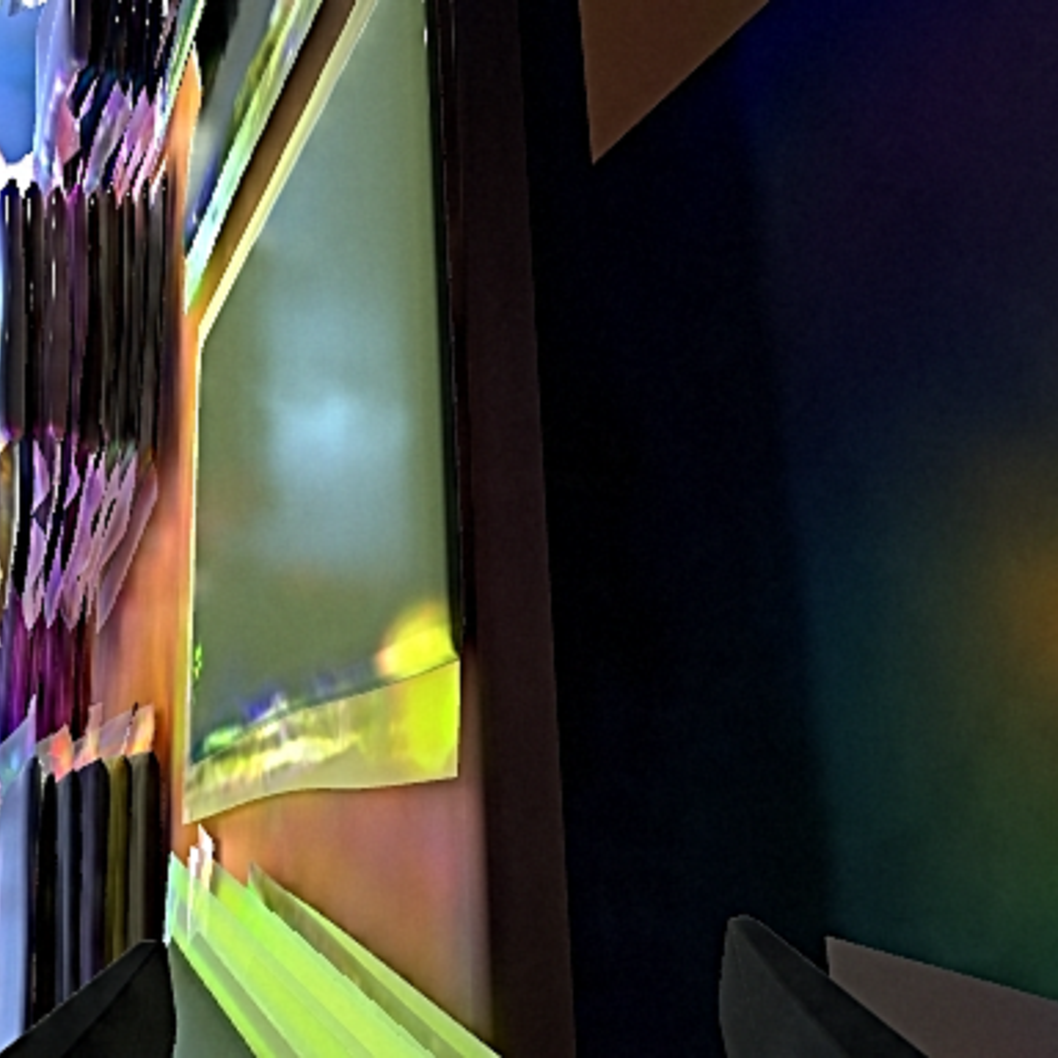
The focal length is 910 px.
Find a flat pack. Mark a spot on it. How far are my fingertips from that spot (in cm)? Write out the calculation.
Where the fingertips would meet: pixel (447, 971), depth ≈ 10.6 cm
Flat pack: pixel (356, 505), depth ≈ 31.7 cm
Forward = object depth − fingertip depth = 31.7 − 10.6 = 21.1 cm
Right of the fingertips ≈ -3.6 cm
Down from the fingertips ≈ -6.0 cm
Distance = √(forward² + right² + down²) = √(21.1² + (-3.6)² + (-6.0)²) = 22.2 cm
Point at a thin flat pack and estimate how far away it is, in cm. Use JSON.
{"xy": [17, 943], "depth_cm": 59.2}
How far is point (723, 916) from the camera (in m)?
0.53
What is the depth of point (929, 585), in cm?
43.1
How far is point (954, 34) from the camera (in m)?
0.44
